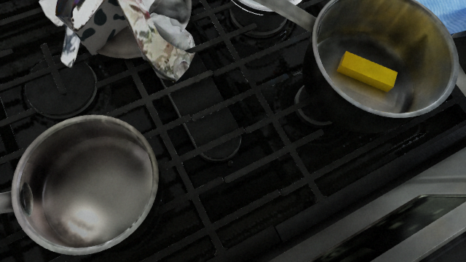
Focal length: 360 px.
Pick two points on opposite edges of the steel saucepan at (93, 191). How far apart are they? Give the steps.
Physical span ≈ 15.9 cm
Edge pixels: (32, 142), (142, 231)
Span in pixels = √((142 - 32)² + (231 - 142)²) = 141 px
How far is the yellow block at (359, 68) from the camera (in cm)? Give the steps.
Physical span ≈ 8.5 cm
Edge pixels: (340, 60), (394, 83)
Span in pixels = √((394 - 340)² + (83 - 60)²) = 59 px
Depth = focal length × physical span / span in pixels = 360 × 8.5 / 59 = 51.9 cm
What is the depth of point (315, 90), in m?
0.483
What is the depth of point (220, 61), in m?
0.615
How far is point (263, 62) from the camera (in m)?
0.623
